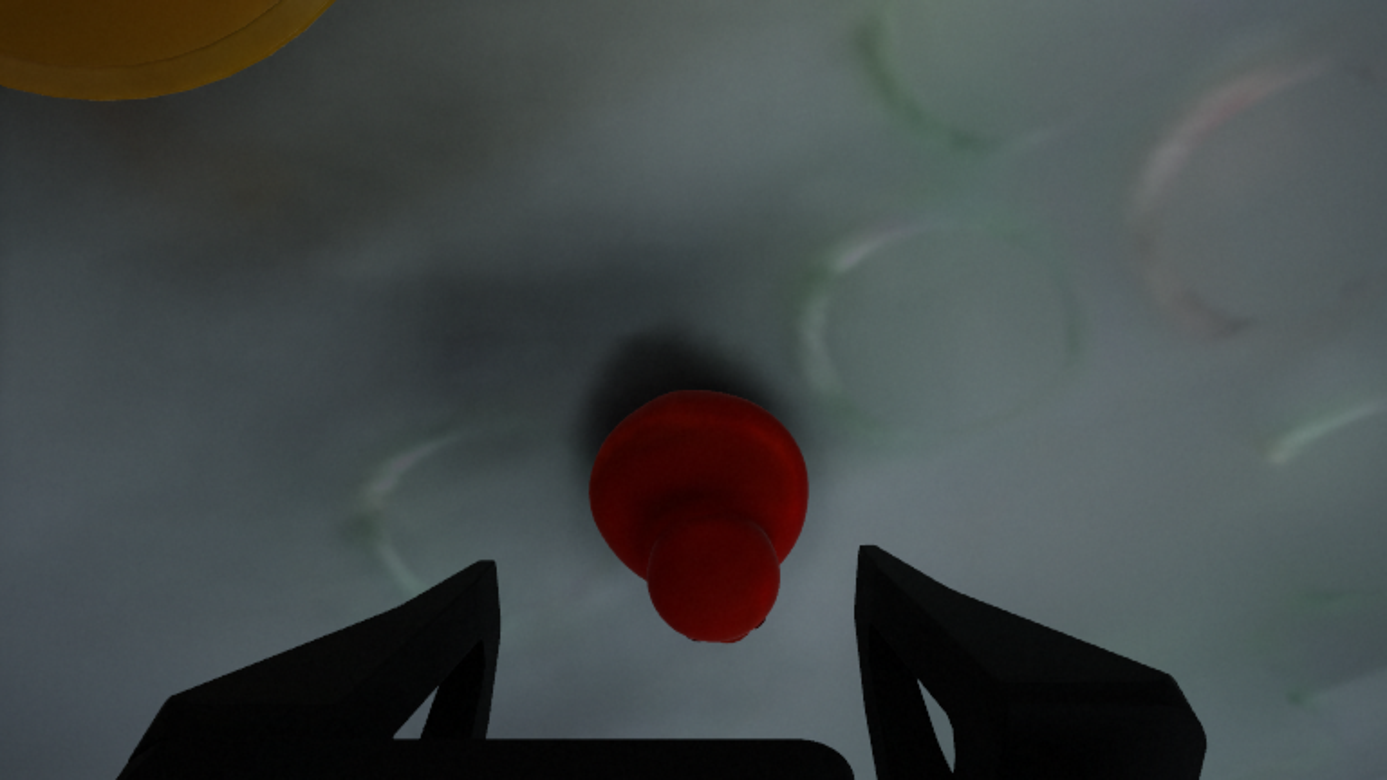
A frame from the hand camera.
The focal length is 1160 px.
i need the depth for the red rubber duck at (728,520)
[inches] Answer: 9.5in.
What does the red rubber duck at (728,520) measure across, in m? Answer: 0.047m.
